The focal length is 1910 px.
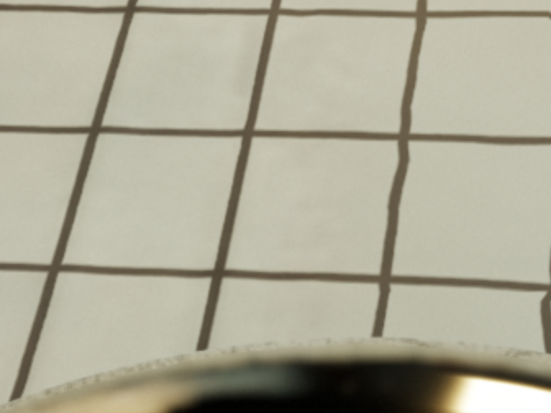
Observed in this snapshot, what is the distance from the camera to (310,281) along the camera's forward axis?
1.452ft

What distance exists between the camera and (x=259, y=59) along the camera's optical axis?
0.499 meters

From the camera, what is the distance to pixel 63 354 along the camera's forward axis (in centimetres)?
43.4

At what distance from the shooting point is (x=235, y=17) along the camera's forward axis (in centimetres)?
51.2

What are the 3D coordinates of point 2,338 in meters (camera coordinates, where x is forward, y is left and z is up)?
(0.440, 0.063, -0.030)

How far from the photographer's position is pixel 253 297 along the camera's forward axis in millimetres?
441

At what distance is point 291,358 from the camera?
217 mm

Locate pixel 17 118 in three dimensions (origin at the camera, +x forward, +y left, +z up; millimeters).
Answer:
(493, 66, 23)

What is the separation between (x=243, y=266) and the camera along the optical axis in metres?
0.448

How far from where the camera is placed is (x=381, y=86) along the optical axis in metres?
0.487

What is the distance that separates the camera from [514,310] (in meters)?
0.431

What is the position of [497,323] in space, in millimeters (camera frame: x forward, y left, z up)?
(428, -50, -26)
